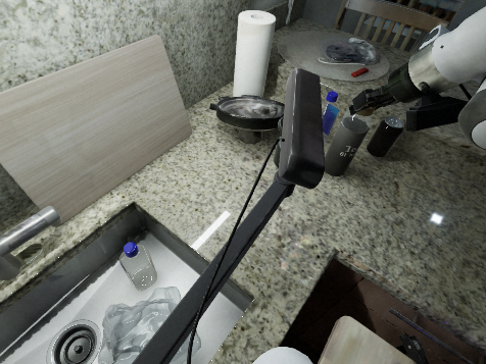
greater camera distance (the paper towel roll at 253,73, the bottle at 341,158):
The paper towel roll
width of the paper towel roll at 253,73 in scene:
10.9 centimetres
farther one between the cutting board at 38,140 and the round placemat at 306,58:
The round placemat
the cutting board at 38,140 end-to-end length:
45.3 centimetres
sensor-to-black can at 392,130 distance:
78.4 centimetres
